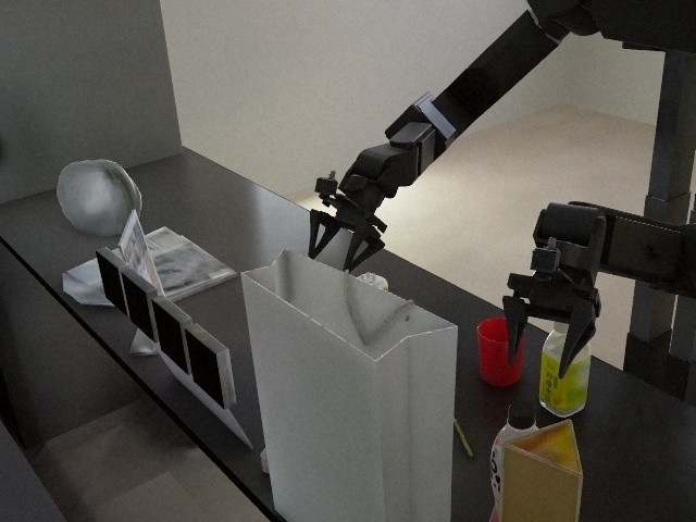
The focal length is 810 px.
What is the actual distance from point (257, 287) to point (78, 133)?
145.9cm

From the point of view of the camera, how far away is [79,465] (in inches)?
90.79

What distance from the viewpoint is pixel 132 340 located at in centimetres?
146.8

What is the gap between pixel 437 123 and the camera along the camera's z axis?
1504mm

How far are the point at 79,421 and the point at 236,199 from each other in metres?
0.934

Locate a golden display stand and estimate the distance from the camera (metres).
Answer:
(543,452), 0.825 metres

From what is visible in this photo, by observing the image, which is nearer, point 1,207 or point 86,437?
point 1,207

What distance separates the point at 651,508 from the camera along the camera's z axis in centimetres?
104.1

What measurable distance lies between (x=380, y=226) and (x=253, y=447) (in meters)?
0.401

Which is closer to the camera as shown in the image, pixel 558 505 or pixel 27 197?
pixel 558 505

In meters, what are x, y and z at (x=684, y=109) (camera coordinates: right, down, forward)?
(0.589, -0.265, 1.424)

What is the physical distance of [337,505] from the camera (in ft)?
3.011

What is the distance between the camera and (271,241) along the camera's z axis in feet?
5.920

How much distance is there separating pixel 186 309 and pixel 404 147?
20.90 inches

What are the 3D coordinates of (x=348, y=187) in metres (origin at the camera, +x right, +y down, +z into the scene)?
(0.001, -0.119, 1.325)

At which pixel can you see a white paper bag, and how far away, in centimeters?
[351,384], 79.9 centimeters

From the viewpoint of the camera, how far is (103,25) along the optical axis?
6.918 ft

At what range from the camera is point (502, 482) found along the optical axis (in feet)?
2.838

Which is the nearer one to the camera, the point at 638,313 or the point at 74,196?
the point at 638,313
